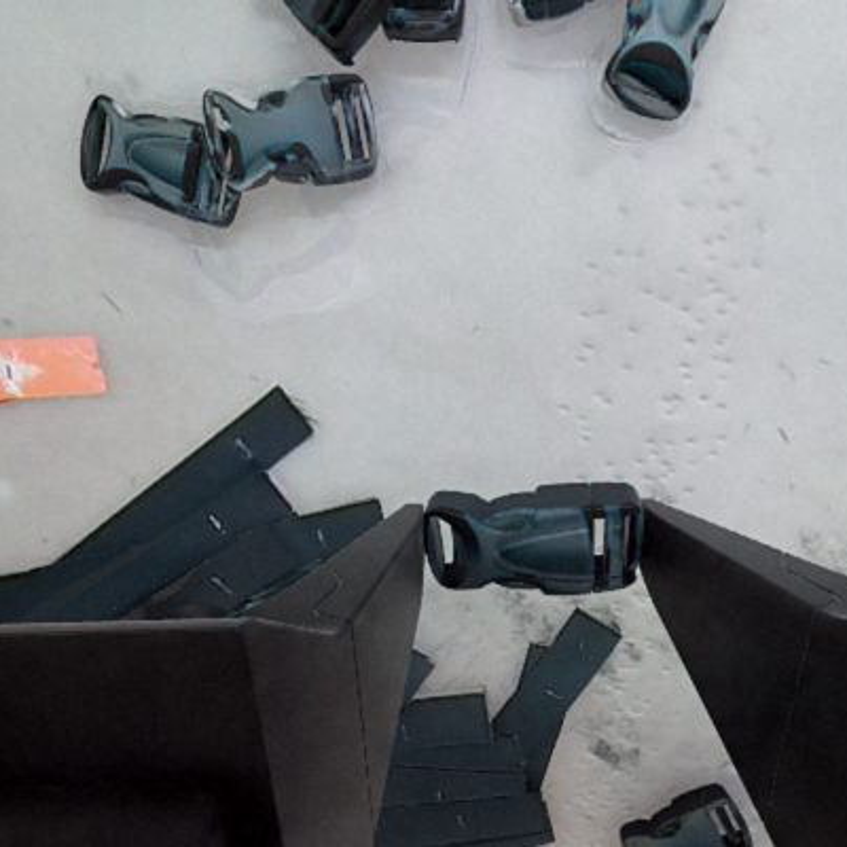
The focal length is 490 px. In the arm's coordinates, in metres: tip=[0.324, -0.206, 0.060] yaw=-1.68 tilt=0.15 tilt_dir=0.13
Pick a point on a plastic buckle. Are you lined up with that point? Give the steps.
Plastic buckle: pixel (301, 128)
Going straight down, the gripper lands at: (506, 461)
Gap right in the image ~ -0.060 m
Gap up in the image ~ 0.103 m
Image right, in the arm's axes = (cos(yaw), sin(yaw)) = (cos(-1.68), sin(-1.68)) = (-0.109, -0.994)
Image up, in the arm's axes = (-sin(yaw), cos(yaw)) = (0.994, -0.109)
Move = gap right * image right + gap up * image up = -0.060 * (-0.109, -0.994) + 0.103 * (0.994, -0.109) = (0.109, 0.048) m
New position = tip + move = (0.324, -0.206) + (0.109, 0.048) = (0.433, -0.158) m
Length of the move = sqrt(0.109**2 + 0.048**2) = 0.119 m
Lined up (within 0.02 m)? 0.119 >= 0.02, so no
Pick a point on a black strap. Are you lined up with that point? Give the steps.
Black strap: pixel (416, 822)
Going straight down, the gripper lands at: (506, 461)
Gap right in the image ~ -0.037 m
Gap up in the image ~ -0.143 m
Image right, in the arm's axes = (cos(yaw), sin(yaw)) = (cos(-1.68), sin(-1.68)) = (-0.109, -0.994)
Image up, in the arm's axes = (-sin(yaw), cos(yaw)) = (0.994, -0.109)
Move = gap right * image right + gap up * image up = -0.037 * (-0.109, -0.994) + (-0.143) * (0.994, -0.109) = (-0.138, 0.052) m
New position = tip + move = (0.324, -0.206) + (-0.138, 0.052) = (0.186, -0.154) m
Length of the move = sqrt((-0.138)**2 + 0.052**2) = 0.147 m
Lined up (within 0.02 m)? 0.147 >= 0.02, so no
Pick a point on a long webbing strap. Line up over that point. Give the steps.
Long webbing strap: pixel (145, 536)
Going straight down, the gripper lands at: (506, 461)
Gap right in the image ~ -0.130 m
Gap up in the image ~ -0.025 m
Image right, in the arm's axes = (cos(yaw), sin(yaw)) = (cos(-1.68), sin(-1.68)) = (-0.109, -0.994)
Image up, in the arm's axes = (-sin(yaw), cos(yaw)) = (0.994, -0.109)
Move = gap right * image right + gap up * image up = -0.130 * (-0.109, -0.994) + (-0.025) * (0.994, -0.109) = (-0.011, 0.132) m
New position = tip + move = (0.324, -0.206) + (-0.011, 0.132) = (0.313, -0.074) m
Length of the move = sqrt((-0.011)**2 + 0.132**2) = 0.132 m
Lined up to begin with (within 0.02 m)? 0.132 >= 0.02, so no
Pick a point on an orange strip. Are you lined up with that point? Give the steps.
Orange strip: pixel (30, 371)
Going straight down, the gripper lands at: (506, 461)
Gap right in the image ~ -0.162 m
Gap up in the image ~ 0.034 m
Image right, in the arm's axes = (cos(yaw), sin(yaw)) = (cos(-1.68), sin(-1.68)) = (-0.109, -0.994)
Image up, in the arm's axes = (-sin(yaw), cos(yaw)) = (0.994, -0.109)
Move = gap right * image right + gap up * image up = -0.162 * (-0.109, -0.994) + 0.034 * (0.994, -0.109) = (0.051, 0.157) m
New position = tip + move = (0.324, -0.206) + (0.051, 0.157) = (0.375, -0.049) m
Length of the move = sqrt(0.051**2 + 0.157**2) = 0.165 m
Lined up (within 0.02 m)? 0.165 >= 0.02, so no
